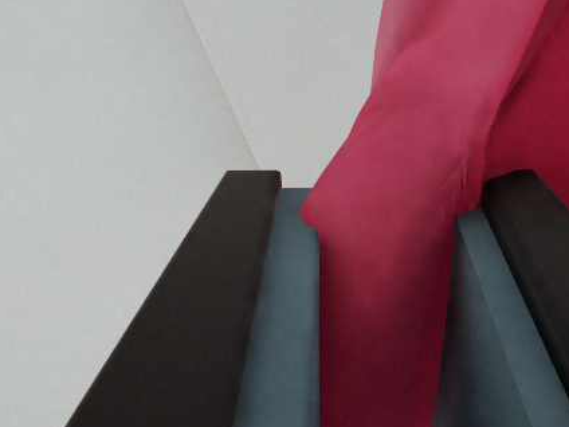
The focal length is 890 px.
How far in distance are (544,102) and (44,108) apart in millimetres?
409

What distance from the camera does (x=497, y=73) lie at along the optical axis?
0.184 feet

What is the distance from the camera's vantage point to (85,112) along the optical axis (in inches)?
17.94

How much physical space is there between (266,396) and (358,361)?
20 mm

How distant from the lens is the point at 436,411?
69 mm

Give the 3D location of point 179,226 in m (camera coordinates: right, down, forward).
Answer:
(-0.057, 0.007, 0.486)

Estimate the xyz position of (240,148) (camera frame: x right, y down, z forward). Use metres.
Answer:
(-0.024, -0.036, 0.501)

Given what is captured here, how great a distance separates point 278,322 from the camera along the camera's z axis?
0.04 metres

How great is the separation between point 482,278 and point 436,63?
0.65 inches

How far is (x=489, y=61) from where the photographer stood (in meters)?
0.06

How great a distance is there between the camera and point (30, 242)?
1.465 ft

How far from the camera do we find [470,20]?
2.28 inches

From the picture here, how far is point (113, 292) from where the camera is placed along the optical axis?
0.47 metres

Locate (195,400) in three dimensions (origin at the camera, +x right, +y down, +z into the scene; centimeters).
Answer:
(-0.4, 0.8, 3.6)

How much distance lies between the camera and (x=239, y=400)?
3.7cm

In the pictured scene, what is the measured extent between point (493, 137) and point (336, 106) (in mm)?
341
